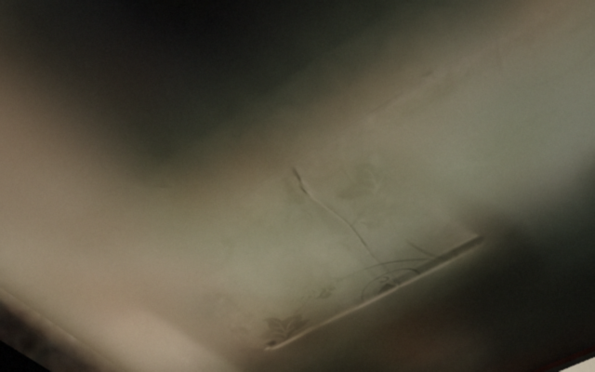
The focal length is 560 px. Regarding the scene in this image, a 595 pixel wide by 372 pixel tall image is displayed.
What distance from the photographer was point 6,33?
699 mm

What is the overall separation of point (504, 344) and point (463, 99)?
1.873ft

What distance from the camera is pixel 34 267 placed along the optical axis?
927mm

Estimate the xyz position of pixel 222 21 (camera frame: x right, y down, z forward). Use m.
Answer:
(-0.095, -0.208, 0.705)

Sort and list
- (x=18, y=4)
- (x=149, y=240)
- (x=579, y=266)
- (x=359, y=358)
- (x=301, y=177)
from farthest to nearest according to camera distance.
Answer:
(x=359, y=358) > (x=579, y=266) > (x=149, y=240) > (x=301, y=177) > (x=18, y=4)

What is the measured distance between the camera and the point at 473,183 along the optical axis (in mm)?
874

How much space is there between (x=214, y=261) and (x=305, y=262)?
0.507ft

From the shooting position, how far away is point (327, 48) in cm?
73.3

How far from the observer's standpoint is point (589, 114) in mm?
812

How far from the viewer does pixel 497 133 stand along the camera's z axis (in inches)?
32.38

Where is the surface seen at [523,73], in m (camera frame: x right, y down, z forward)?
(0.312, -0.155, 0.769)

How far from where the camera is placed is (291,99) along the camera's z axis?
77.3 centimetres

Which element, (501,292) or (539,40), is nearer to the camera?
(539,40)

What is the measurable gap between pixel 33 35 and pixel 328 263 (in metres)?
0.564

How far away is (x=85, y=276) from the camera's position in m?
0.945

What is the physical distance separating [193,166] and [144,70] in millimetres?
162

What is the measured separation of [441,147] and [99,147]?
1.638 ft

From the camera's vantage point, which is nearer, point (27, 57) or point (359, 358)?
point (27, 57)

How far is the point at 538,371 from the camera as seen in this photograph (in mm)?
1156

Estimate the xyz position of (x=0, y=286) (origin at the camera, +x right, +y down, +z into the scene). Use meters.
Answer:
(-0.506, 0.172, 0.949)

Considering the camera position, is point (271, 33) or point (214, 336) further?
point (214, 336)

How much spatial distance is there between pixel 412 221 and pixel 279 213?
0.718 ft

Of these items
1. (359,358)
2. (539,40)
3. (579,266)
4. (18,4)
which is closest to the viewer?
(18,4)
